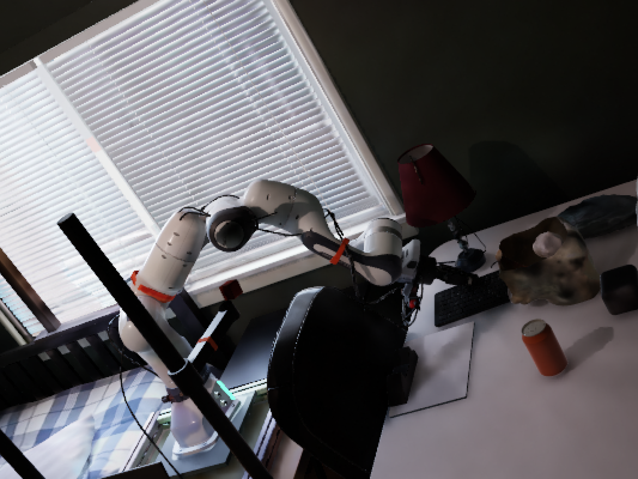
the small black cube at column 615, row 284 or the spot at column 10, row 478 in front: the small black cube at column 615, row 284
range to the brown hollow container at column 553, row 246: 2.1 m
closer to viewer the spot at column 151, row 363 vs the spot at column 278, row 323: the spot at column 151, row 363
depth to the spot at column 141, row 448: 2.4 m
